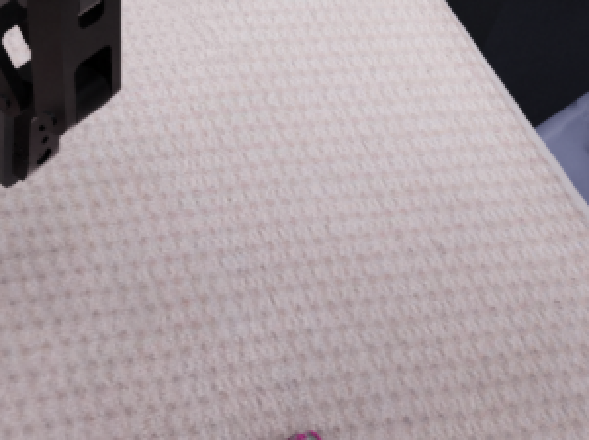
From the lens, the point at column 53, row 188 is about 520mm away.
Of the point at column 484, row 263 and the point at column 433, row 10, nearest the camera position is the point at column 484, row 263.
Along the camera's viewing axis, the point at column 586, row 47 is 887mm out.
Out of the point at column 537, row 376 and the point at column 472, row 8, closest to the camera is the point at column 537, row 376.
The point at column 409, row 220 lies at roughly 552mm from the camera.
